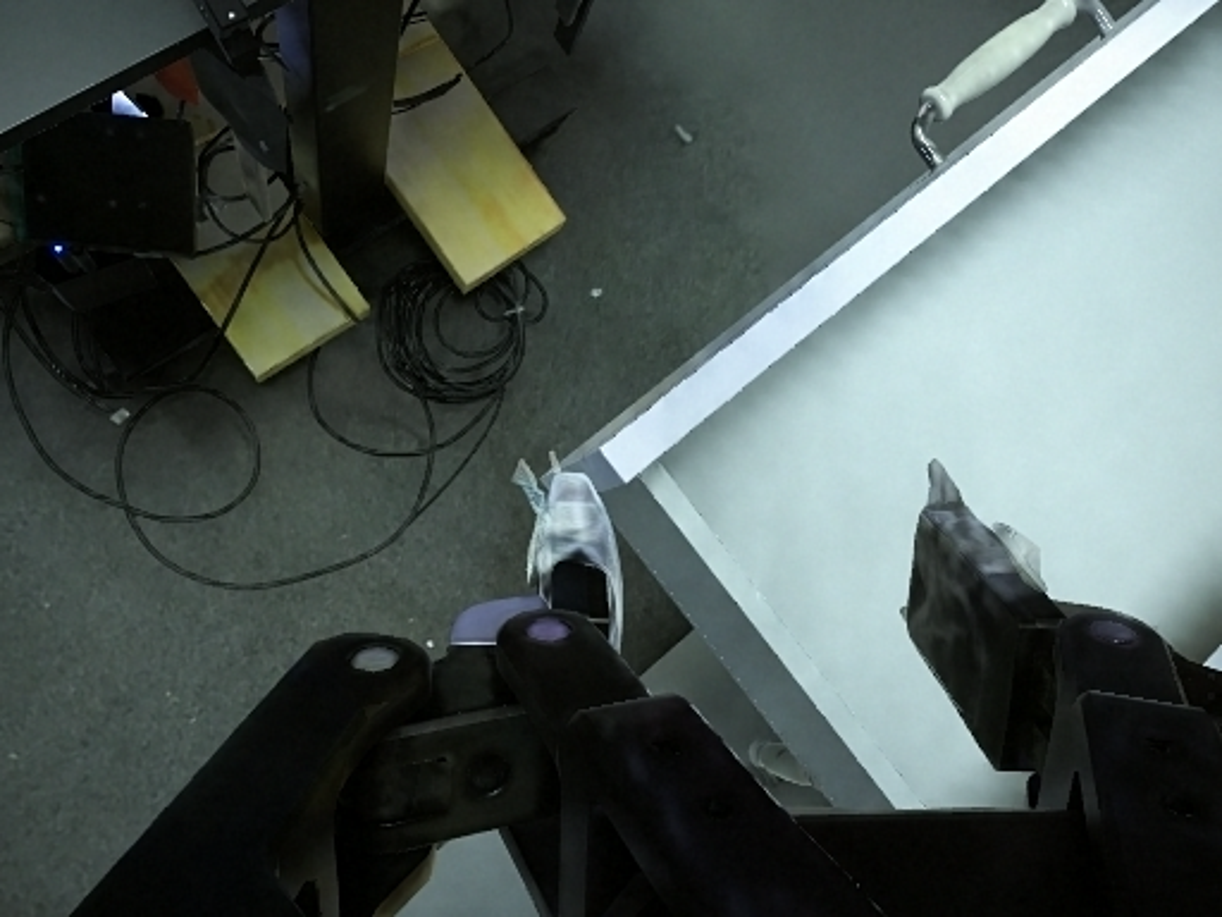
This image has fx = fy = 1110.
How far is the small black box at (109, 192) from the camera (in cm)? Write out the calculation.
True span ≈ 13.3 cm
Edge pixels: (104, 250), (117, 115)
Span in pixels = √((117 − 104)² + (250 − 115)²) = 136 px
Distance = focal length × true span / span in pixels = 1110 × 13.3 / 136 = 108.6 cm
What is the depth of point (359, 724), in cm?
10.5
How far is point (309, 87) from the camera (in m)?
0.84
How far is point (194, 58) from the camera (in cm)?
54.1
